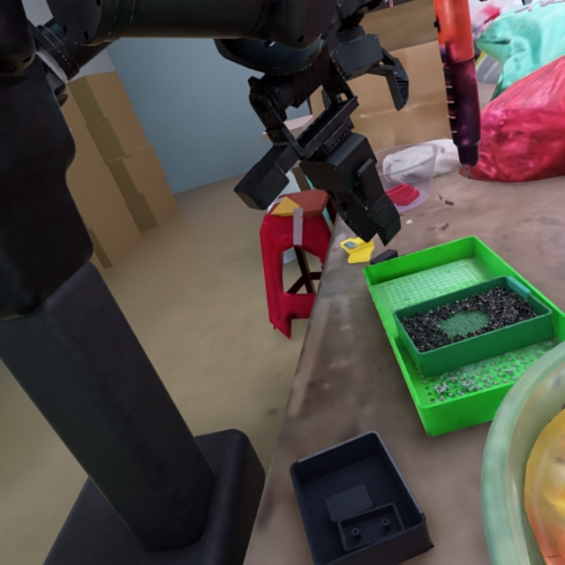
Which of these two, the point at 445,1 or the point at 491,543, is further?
the point at 445,1

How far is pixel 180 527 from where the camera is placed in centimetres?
85.1

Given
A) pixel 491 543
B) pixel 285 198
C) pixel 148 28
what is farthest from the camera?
pixel 285 198

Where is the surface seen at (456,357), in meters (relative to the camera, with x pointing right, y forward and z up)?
(0.151, 0.381, -0.065)

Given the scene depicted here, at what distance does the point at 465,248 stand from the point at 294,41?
31.5 cm

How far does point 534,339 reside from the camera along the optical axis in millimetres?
379

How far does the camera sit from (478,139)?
1.785 ft

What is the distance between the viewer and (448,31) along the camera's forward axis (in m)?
0.488

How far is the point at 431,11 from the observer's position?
97.1cm

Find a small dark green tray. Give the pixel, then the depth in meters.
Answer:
[535, 329], 0.374 meters

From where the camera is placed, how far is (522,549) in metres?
0.165

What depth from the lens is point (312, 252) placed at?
1620mm

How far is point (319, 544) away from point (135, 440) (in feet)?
1.812

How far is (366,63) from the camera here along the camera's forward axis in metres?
0.719

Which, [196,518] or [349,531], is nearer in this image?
[349,531]

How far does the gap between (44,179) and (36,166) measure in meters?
0.029

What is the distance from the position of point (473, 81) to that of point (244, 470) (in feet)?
3.041

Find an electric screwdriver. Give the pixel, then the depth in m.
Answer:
[465,134], 0.539 m

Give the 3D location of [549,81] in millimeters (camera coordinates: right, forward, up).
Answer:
(416, 686, 313)
